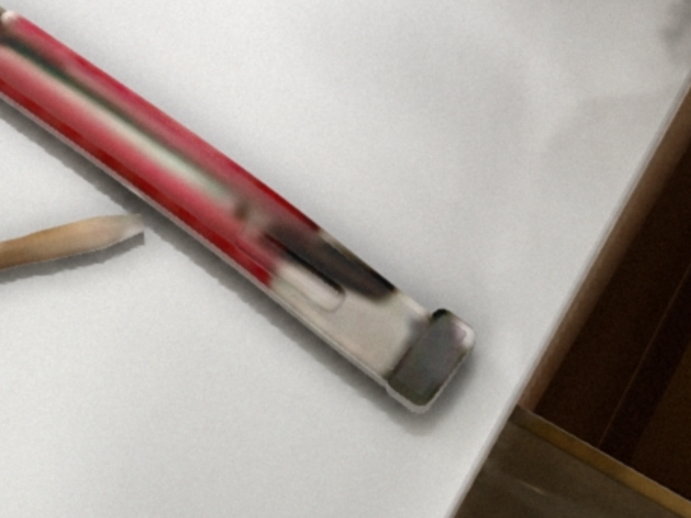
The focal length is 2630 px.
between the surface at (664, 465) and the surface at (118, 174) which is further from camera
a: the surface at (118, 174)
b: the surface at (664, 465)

b

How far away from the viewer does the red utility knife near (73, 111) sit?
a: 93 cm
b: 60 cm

b

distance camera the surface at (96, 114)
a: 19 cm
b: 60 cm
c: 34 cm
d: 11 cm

b

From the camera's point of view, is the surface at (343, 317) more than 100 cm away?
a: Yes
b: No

b

